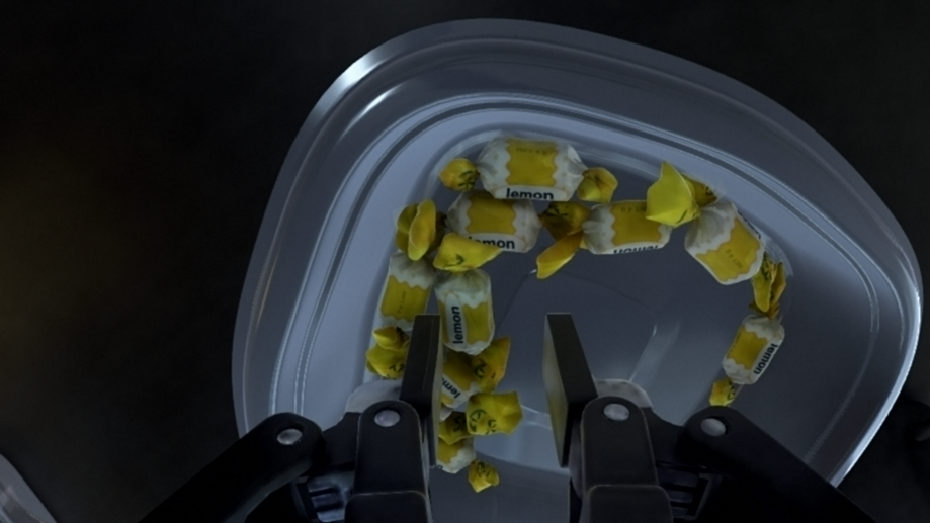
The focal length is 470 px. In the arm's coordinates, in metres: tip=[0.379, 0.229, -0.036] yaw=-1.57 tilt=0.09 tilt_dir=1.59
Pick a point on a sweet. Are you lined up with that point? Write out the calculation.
Sweet: at (474, 300)
Where the gripper would land: (497, 309)
Error right in the image ~ -0.006 m
Error up in the image ~ 0.010 m
Image right, in the arm's axes = (cos(yaw), sin(yaw)) = (cos(-1.57), sin(-1.57)) = (0.001, -1.000)
Image up, in the arm's axes = (-sin(yaw), cos(yaw)) = (1.000, 0.001)
Move = error right * image right + error up * image up = -0.006 * (0.001, -1.000) + 0.010 * (1.000, 0.001) = (0.010, 0.006) m
New position = tip + move = (0.379, 0.229) + (0.010, 0.006) = (0.389, 0.235) m
Distance to move = sqrt(0.010**2 + 0.006**2) = 0.012 m
Lined up (within 0.02 m)? 0.012 < 0.02, so yes
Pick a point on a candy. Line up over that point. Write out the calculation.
Candy: at (509, 155)
Where the gripper would land: (497, 309)
Error right in the image ~ 0.002 m
Error up in the image ~ 0.050 m
Image right, in the arm's axes = (cos(yaw), sin(yaw)) = (cos(-1.57), sin(-1.57)) = (0.001, -1.000)
Image up, in the arm's axes = (-sin(yaw), cos(yaw)) = (1.000, 0.001)
Move = error right * image right + error up * image up = 0.002 * (0.001, -1.000) + 0.050 * (1.000, 0.001) = (0.050, -0.002) m
New position = tip + move = (0.379, 0.229) + (0.050, -0.002) = (0.429, 0.227) m
Distance to move = sqrt(0.050**2 + (-0.002)**2) = 0.050 m
Lined up already (within 0.02 m)? 0.050 >= 0.02, so no
